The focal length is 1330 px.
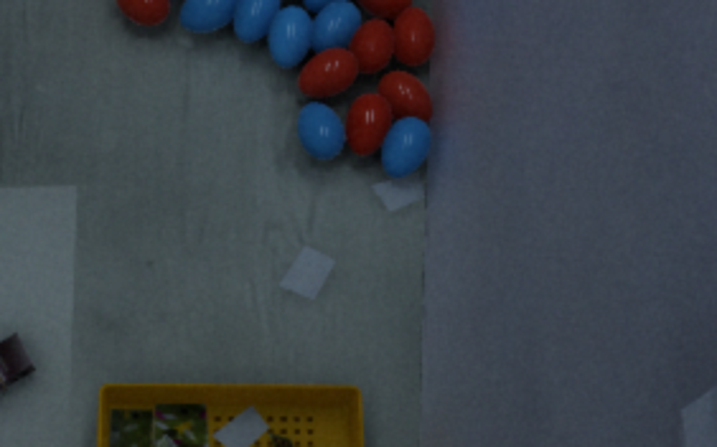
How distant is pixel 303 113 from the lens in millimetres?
833

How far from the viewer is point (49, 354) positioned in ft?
2.52

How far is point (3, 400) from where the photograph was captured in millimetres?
752

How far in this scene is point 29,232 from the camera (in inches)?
31.36

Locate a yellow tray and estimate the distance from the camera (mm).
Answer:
[339,415], 767 mm

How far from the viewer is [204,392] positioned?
2.421 feet

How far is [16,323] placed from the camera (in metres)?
0.77

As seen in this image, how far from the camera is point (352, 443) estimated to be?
0.75m

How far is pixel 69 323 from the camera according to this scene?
0.78m
